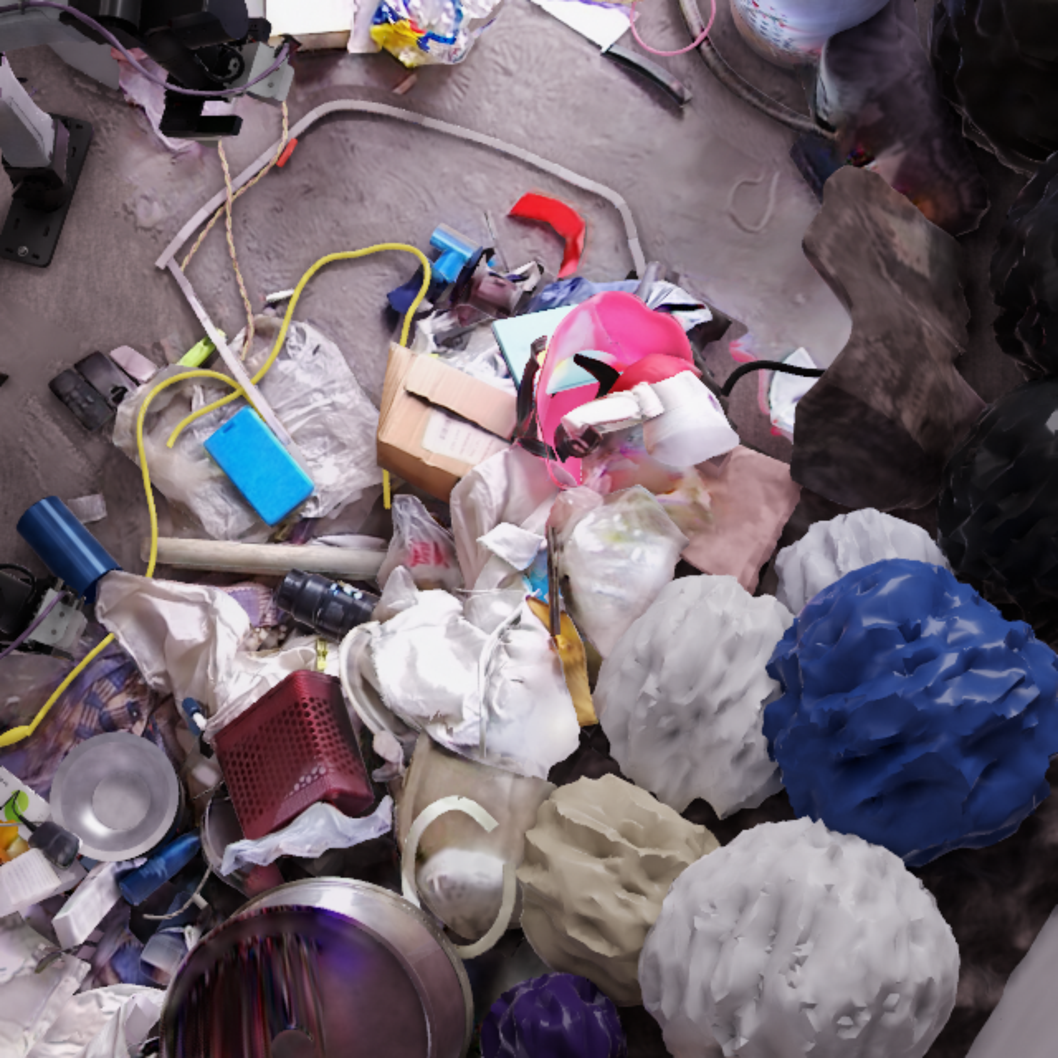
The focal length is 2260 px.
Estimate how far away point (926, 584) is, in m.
2.373
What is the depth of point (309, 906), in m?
2.314
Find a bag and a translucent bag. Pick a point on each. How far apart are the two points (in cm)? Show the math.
Bag: pixel (706, 713), depth ≈ 243.7 cm
Translucent bag: pixel (597, 567), depth ≈ 253.8 cm
Difference across the image ≈ 19.3 cm
Depth difference = 253.8 − 243.7 = 10.1 cm
Total distance = √(difference across the image² + depth difference²) = √(19.3² + 10.1²) = 21.8 cm
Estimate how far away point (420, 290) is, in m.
2.765
